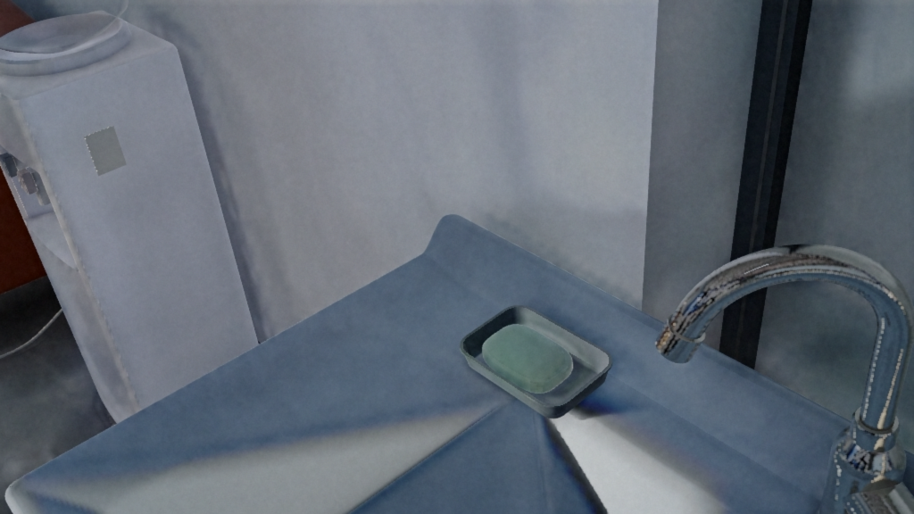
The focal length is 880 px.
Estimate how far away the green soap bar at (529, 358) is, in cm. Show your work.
True span ≈ 8.2 cm
Edges: (492, 334), (563, 381)
Apparent span = √((563 - 492)² + (381 - 334)²) = 85 px
Distance = focal length × true span / apparent span = 880 × 8.2 / 85 = 84.9 cm
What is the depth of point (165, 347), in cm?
167.3
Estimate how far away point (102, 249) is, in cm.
150.5
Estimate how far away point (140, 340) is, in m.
1.628
